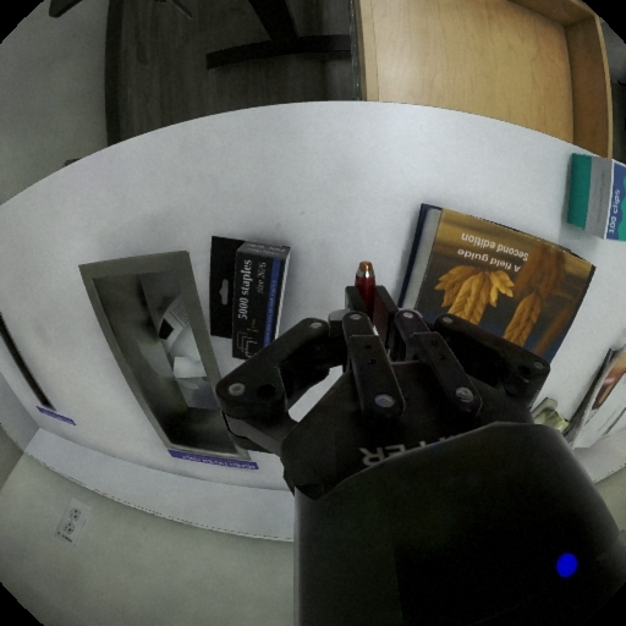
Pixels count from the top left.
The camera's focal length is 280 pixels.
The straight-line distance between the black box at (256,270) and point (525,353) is 7 inches.
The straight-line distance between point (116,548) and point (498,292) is 29 inches.
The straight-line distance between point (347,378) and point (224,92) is 46 inches.
